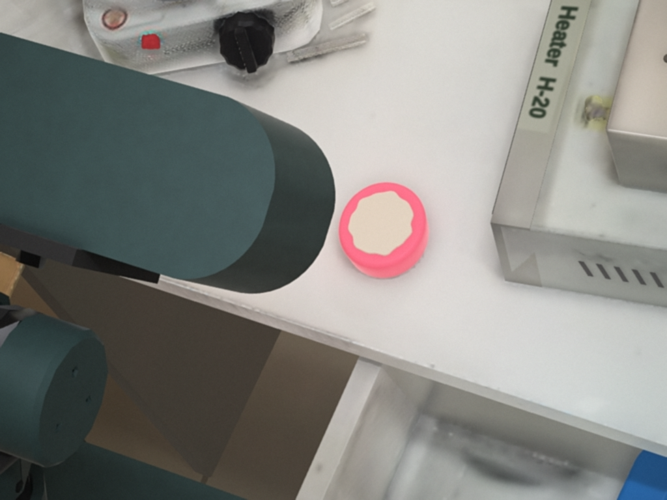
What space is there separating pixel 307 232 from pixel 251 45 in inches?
26.74

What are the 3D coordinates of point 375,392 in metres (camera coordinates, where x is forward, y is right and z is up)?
(1.164, 0.022, -0.076)

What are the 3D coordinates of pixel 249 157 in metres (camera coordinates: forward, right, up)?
(0.481, -0.019, 0.020)

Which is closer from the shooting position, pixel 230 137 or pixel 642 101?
pixel 230 137

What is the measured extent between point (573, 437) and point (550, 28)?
254 millimetres

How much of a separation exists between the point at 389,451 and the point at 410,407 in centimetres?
2.9

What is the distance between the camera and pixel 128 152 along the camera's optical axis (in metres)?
0.491

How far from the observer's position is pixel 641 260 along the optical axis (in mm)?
1054

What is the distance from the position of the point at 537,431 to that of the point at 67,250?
30.32 inches

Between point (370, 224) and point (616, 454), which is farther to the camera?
point (616, 454)

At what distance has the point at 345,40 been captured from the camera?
1.207 m

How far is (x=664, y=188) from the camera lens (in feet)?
3.407

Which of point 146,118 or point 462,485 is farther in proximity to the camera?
point 462,485

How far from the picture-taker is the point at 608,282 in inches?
43.02

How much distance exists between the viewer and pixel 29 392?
49.7 centimetres

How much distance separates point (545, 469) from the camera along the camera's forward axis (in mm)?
1222

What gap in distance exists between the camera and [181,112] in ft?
1.599
